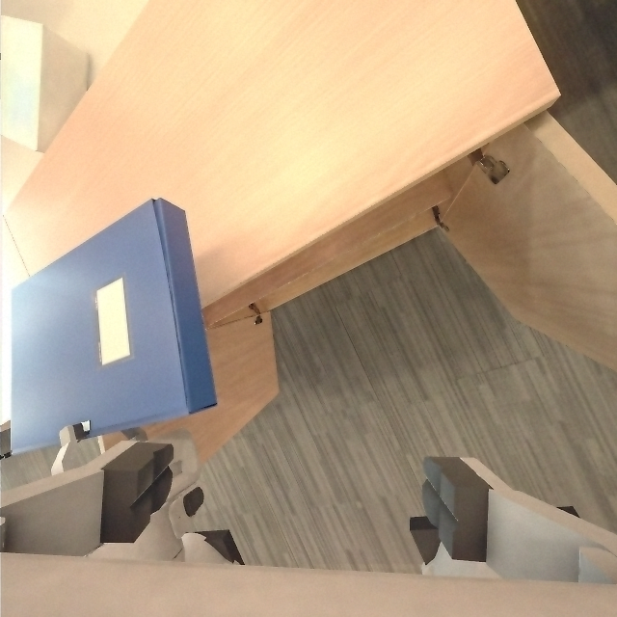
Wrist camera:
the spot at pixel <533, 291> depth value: 57 centimetres
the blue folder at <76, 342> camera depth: 31 centimetres
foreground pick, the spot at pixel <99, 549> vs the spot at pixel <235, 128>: The spot at pixel <99, 549>
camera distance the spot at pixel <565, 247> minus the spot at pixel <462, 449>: -80 centimetres
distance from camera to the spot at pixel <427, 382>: 115 centimetres
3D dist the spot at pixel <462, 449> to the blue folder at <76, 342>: 139 centimetres
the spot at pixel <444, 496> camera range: 7 centimetres
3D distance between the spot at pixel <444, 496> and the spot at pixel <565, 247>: 43 centimetres
